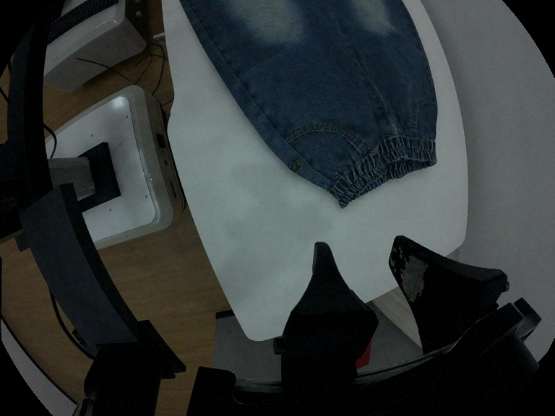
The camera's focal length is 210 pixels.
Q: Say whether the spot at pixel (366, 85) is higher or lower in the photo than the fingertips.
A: higher
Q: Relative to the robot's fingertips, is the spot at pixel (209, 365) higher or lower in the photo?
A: lower
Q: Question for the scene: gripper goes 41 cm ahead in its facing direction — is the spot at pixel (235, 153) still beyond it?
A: nope
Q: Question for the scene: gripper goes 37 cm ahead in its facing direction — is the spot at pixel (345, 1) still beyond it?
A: nope
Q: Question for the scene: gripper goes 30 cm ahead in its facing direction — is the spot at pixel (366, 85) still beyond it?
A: nope
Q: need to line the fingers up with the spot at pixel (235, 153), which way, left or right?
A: left
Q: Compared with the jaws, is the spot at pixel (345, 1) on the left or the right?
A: right
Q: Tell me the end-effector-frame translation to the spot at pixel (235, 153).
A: 10.6 cm left, then 3.7 cm up, then 17.9 cm forward
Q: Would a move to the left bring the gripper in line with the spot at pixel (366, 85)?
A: nope
